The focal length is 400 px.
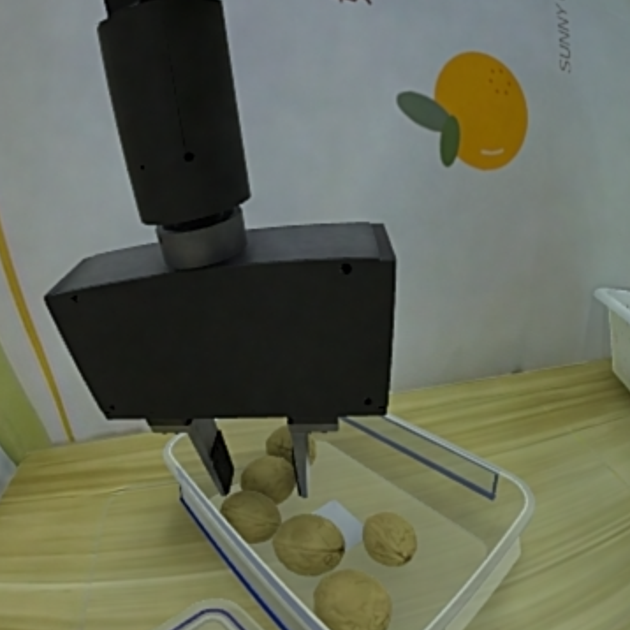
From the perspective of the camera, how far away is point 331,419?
194 millimetres

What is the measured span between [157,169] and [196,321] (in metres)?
0.065

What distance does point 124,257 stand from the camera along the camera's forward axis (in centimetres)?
17.8

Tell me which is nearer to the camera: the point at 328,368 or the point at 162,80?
the point at 162,80

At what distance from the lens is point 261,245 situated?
16.5 centimetres

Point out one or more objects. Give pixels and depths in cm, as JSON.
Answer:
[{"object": "walnut", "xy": [349, 600], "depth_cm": 14.4}]

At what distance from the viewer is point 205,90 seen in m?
0.119

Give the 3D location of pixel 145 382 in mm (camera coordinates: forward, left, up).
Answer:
(182, 84, -31)

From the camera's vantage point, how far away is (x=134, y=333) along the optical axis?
166mm

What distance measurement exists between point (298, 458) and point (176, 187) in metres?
0.163

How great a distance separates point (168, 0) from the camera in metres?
0.097

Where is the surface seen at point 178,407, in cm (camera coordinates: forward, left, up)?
(19.0, 7.0, -4.5)

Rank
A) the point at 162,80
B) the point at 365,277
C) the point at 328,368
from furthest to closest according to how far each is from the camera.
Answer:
the point at 328,368, the point at 365,277, the point at 162,80

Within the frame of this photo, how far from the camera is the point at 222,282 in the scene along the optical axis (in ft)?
0.500

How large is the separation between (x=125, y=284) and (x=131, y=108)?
0.072m

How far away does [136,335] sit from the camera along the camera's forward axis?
167mm

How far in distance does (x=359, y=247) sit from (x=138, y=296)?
9.3 centimetres

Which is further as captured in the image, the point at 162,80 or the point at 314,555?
the point at 314,555
